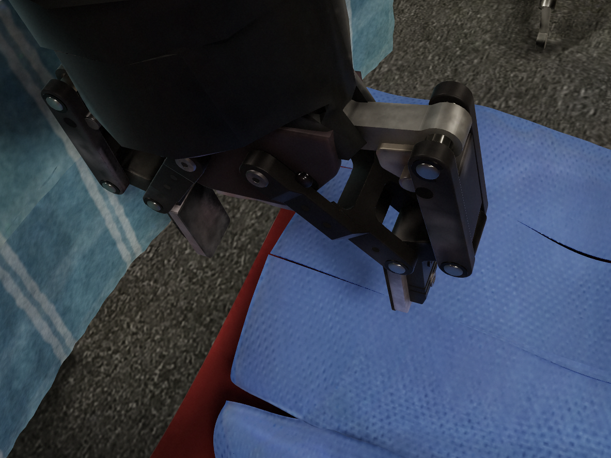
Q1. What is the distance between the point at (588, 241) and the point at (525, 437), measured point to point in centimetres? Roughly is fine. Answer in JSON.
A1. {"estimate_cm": 11}

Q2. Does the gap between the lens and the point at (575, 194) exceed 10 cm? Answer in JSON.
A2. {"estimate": true}

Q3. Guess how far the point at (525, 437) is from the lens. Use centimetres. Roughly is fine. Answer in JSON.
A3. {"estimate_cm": 27}

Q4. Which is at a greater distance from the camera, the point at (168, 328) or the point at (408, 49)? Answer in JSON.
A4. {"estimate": "point at (408, 49)"}

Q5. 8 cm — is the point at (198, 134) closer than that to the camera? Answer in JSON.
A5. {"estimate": false}

